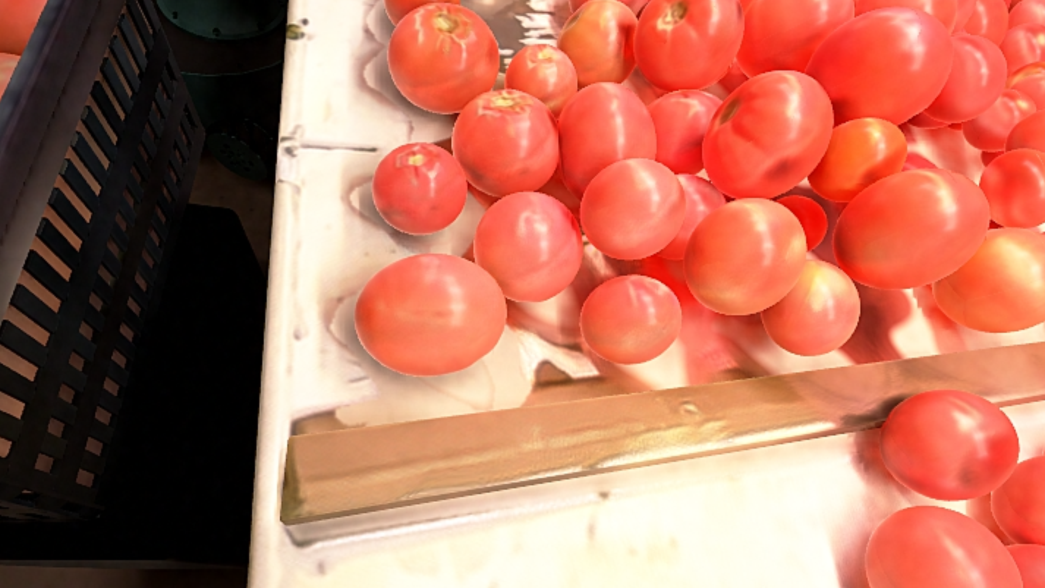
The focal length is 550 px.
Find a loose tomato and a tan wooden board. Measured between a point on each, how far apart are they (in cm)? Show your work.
Loose tomato: at (456, 323), depth ≈ 30.8 cm
Tan wooden board: at (488, 464), depth ≈ 32.3 cm
Offset in the image plane ≈ 8.4 cm
Depth offset = 32.3 − 30.8 = 1.5 cm
Distance = √(offset in the image plane² + depth offset²) = √(8.4² + 1.5²) = 8.5 cm
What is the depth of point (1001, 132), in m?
0.544
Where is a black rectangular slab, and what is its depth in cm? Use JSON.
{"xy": [191, 348], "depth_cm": 55.3}
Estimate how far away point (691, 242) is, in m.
0.371
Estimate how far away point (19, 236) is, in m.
0.359
